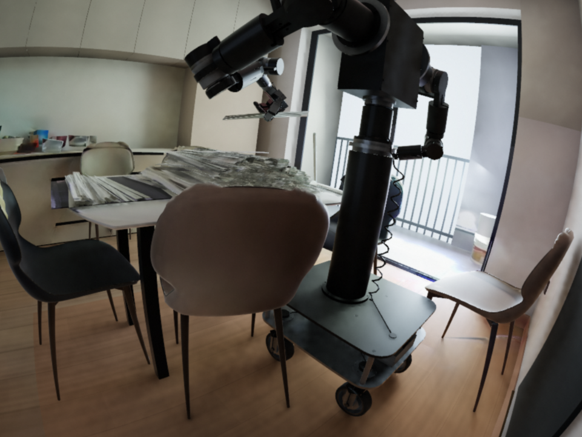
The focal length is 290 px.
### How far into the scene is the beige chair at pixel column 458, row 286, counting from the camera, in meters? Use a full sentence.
Relative to the camera, the beige chair at pixel column 458, row 286 sits at a depth of 1.180m.

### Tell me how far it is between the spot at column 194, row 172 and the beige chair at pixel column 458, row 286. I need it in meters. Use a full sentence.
Measured in 3D, the distance from the spot at column 194, row 172 to the beige chair at pixel column 458, row 286 is 1.247m.

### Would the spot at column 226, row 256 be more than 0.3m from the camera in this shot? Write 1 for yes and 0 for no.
1

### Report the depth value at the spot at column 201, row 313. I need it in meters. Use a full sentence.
The camera is separated from the spot at column 201, row 313 by 0.799m.

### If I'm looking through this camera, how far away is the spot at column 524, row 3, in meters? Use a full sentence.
As far as I can tell, the spot at column 524, row 3 is 1.230m from the camera.

